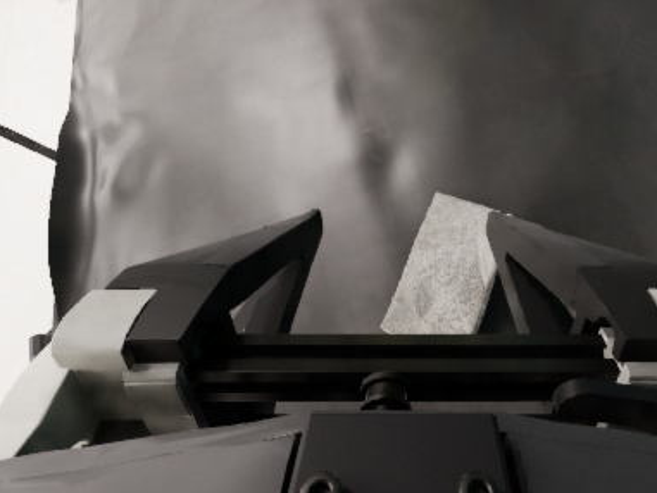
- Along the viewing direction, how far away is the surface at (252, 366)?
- Approximately 3 in
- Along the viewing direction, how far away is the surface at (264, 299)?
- Approximately 6 in
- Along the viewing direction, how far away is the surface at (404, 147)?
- Approximately 13 in
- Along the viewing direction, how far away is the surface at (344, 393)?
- Approximately 3 in
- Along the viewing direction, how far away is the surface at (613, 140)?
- Approximately 10 in
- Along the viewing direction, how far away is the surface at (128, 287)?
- Approximately 4 in
